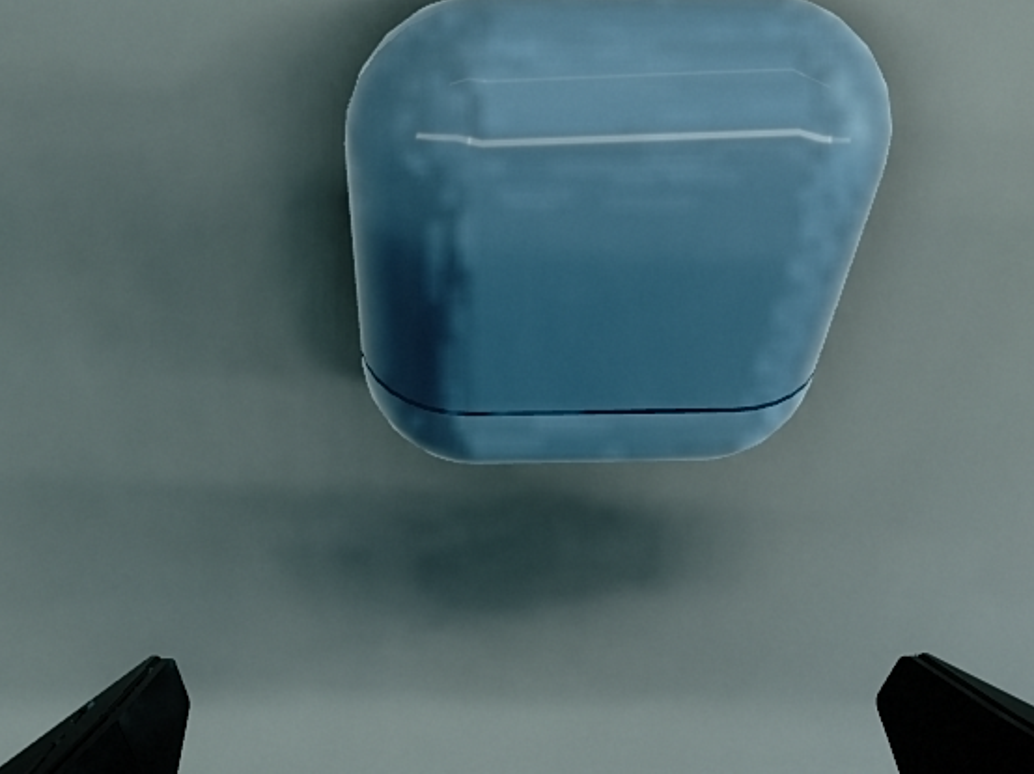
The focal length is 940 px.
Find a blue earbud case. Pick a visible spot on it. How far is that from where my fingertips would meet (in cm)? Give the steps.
Where the fingertips would meet: pixel (536, 644), depth ≈ 11.1 cm
Blue earbud case: pixel (503, 185), depth ≈ 7.0 cm
Forward = object depth - fingertip depth = 7.0 - 11.1 = -4.1 cm
Right of the fingertips ≈ -0.6 cm
Down from the fingertips ≈ -4.8 cm
Straight-line distance = sqrt(forward^2 + right^2 + down^2) = sqrt((-4.1)^2 + (-0.6)^2 + (-4.8)^2) = 6.3 cm
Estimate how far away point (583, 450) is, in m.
0.090
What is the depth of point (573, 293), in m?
0.077
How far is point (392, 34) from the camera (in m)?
0.074
